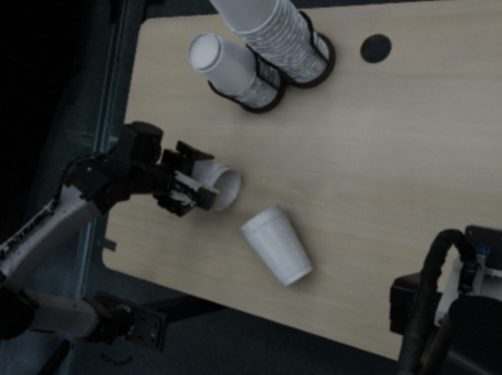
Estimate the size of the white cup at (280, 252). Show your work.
Real size ≈ 11.0 cm
Edges: (264, 224), (297, 279)
Apparent size = sqrt((297 - 264)^2 + (279 - 224)^2) = 64 px
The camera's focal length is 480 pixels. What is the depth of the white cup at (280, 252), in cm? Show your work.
Depth = focal length * real size / apparent size = 480 * 11.0 / 64 = 82.5 cm
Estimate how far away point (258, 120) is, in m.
0.961
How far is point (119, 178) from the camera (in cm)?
77.9
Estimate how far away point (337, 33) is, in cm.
88.8
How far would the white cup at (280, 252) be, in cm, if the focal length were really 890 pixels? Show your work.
Depth = focal length * real size / apparent size = 890 * 11.0 / 64 = 153.0 cm
